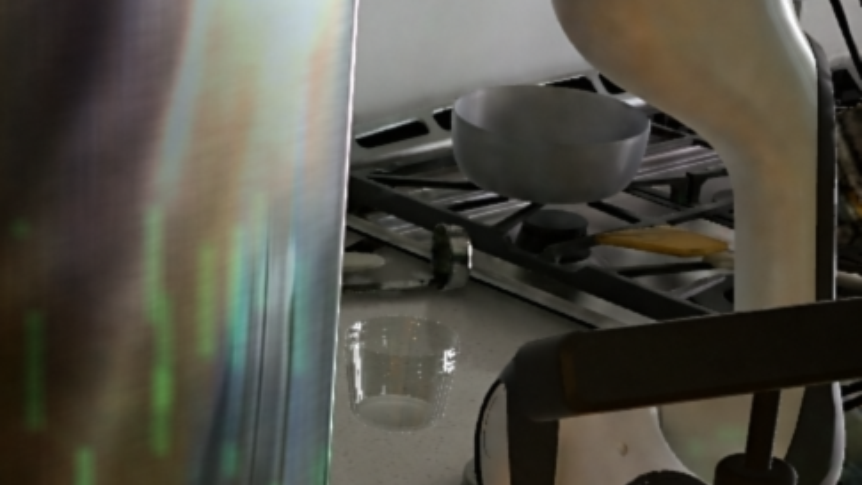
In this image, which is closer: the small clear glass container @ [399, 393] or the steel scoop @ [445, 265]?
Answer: small clear glass container
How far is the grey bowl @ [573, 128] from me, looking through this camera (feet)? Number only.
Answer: 6.3
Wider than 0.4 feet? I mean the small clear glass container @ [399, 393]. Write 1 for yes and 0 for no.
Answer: 0
